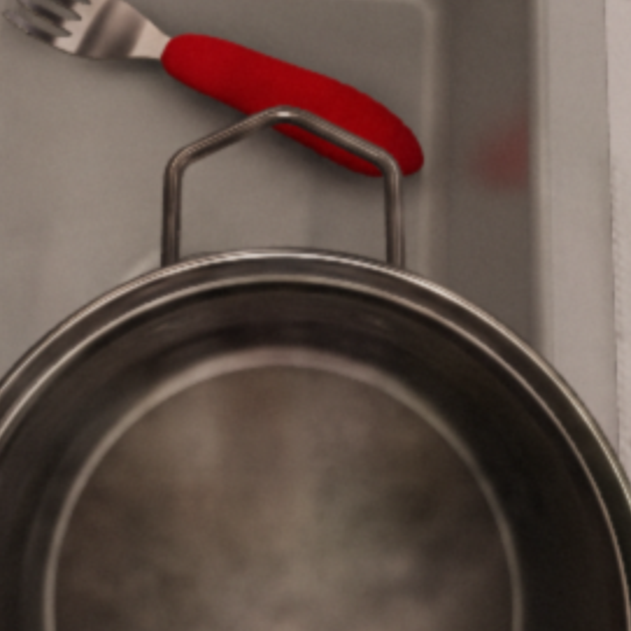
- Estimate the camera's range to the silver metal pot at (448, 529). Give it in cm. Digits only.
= 16.1
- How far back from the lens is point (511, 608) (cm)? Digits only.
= 15.9
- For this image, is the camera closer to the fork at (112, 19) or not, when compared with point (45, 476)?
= No.
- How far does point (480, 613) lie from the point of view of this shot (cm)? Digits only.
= 15.8
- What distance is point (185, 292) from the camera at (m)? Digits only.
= 0.141
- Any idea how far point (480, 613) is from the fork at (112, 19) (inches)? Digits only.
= 8.0
